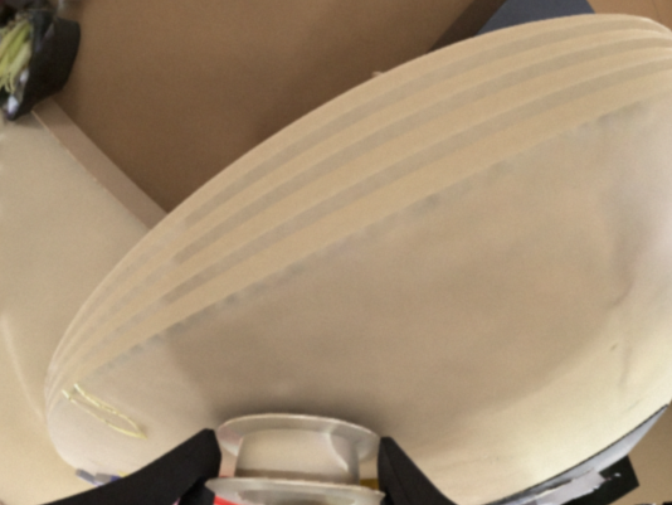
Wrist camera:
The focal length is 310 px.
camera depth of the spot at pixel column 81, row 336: 3.4 inches.
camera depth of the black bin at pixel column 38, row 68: 16.3 inches.
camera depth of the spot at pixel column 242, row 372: 2.7 inches.
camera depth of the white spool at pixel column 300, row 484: 2.2 inches.
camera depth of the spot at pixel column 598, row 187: 1.7 inches.
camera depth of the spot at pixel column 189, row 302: 2.3 inches.
